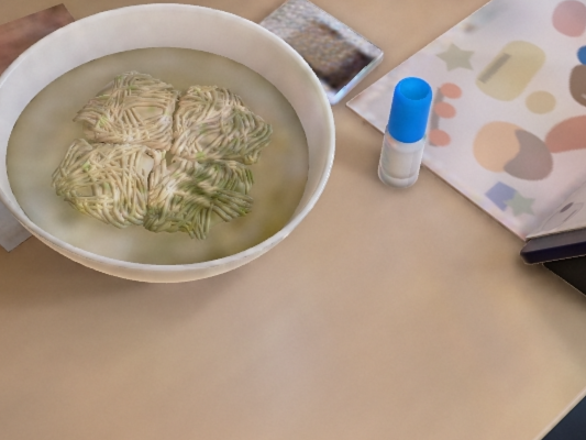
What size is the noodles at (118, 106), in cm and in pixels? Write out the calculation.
Physical span: about 5.3 cm
Endpoints: (88, 101), (172, 117)
Span in pixels = sqrt((172 - 88)^2 + (117 - 101)^2) = 86 px
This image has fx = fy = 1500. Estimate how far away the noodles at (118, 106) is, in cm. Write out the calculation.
Depth = focal length * physical span / span in pixels = 1500 * 5.3 / 86 = 92.4 cm
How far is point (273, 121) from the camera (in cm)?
92.1
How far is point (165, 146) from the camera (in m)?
0.90
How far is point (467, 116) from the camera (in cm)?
103.8
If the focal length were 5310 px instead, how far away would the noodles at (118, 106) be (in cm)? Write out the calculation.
Depth = focal length * physical span / span in pixels = 5310 * 5.3 / 86 = 327.2 cm
